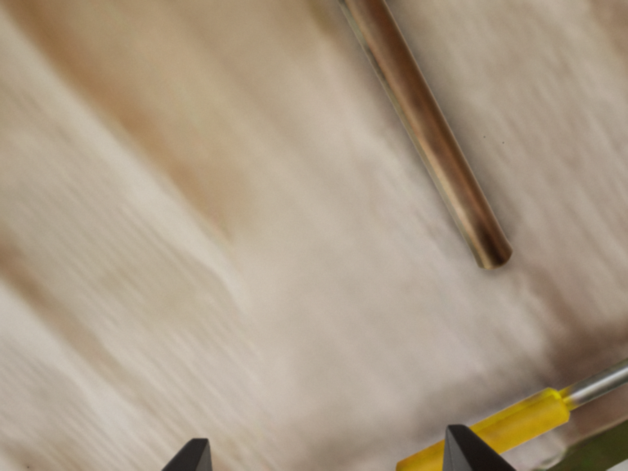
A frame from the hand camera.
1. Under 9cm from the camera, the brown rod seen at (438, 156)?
No
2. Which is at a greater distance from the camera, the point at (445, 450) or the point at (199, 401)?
point at (199, 401)
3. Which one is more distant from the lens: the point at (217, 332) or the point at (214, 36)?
point at (217, 332)
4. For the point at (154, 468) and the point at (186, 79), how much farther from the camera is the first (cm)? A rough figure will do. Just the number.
4
